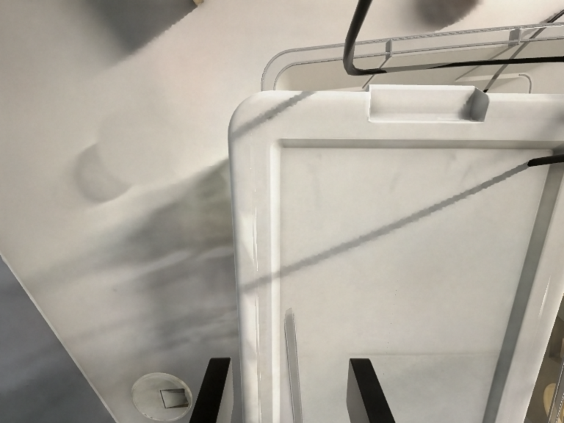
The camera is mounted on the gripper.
Operator: Depth reading at pixel x=226, y=148?
Robot: About 257 mm
Operator: Taking 340 mm as the threshold, is pixel x=393, y=230 beyond it from the camera?
Robot: No
Operator: Find the depth of pixel x=108, y=286.
Robot: About 298 mm
